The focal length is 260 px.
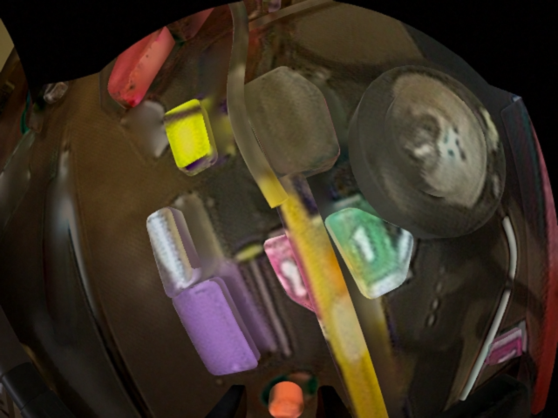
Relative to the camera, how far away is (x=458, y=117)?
73 mm

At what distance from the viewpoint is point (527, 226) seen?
87 millimetres

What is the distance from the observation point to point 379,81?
82mm

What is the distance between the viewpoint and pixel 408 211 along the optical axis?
0.075 m

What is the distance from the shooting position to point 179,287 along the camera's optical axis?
80 millimetres

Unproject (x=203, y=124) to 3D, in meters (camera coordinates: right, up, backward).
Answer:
(-0.027, 0.030, -0.088)

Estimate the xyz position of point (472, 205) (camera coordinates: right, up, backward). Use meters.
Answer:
(0.069, 0.001, -0.075)

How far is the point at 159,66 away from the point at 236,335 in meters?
0.122

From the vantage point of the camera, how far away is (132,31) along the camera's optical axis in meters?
0.012

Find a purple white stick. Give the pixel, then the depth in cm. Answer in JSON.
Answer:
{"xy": [221, 323], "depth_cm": 8.1}

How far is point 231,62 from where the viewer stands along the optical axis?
0.259ft

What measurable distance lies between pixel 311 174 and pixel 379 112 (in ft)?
0.108

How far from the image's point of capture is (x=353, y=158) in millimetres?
88

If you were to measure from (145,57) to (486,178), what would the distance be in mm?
150

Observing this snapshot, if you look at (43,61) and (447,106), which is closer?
(43,61)

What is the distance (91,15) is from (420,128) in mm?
86

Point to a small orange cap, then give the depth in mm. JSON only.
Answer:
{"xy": [289, 401], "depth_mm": 73}

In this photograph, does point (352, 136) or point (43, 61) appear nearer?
point (43, 61)

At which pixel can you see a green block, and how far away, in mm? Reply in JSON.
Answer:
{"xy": [363, 241], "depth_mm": 84}
